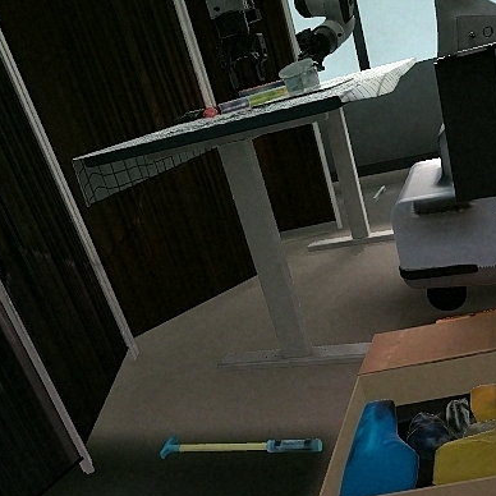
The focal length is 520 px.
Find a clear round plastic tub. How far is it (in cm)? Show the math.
Position in the image: (306, 85)
Edge pixels: (286, 85), (318, 76)
Apparent size = √((318 − 286)² + (85 − 76)²) = 33 px
Physical size ≈ 9.1 cm
Depth = focal length × physical size / apparent size = 520 × 9.1 / 33 = 143.4 cm
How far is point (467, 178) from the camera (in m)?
1.359
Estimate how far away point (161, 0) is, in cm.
189.2
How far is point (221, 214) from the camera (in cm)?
214.4
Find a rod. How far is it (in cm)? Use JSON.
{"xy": [306, 446], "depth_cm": 118.2}
